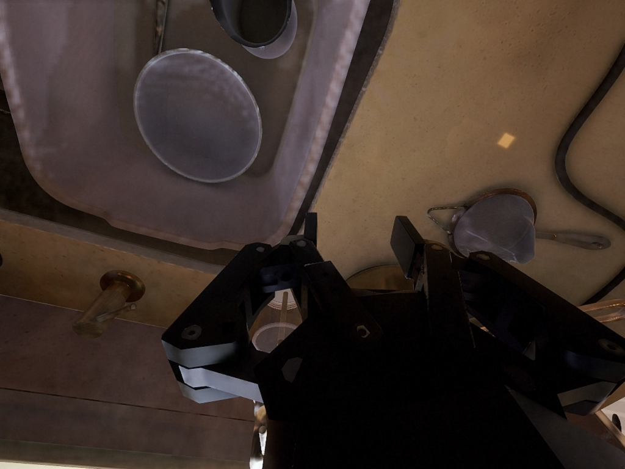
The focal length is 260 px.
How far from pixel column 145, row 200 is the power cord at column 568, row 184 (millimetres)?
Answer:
515
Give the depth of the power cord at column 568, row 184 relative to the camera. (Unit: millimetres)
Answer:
283
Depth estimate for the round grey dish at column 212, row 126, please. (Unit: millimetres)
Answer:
381
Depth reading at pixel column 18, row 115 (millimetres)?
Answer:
261
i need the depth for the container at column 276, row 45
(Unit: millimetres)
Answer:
303
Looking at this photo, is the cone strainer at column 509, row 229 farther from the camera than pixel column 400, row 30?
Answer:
yes
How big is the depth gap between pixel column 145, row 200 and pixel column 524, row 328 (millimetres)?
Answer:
249
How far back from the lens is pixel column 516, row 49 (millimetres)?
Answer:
224
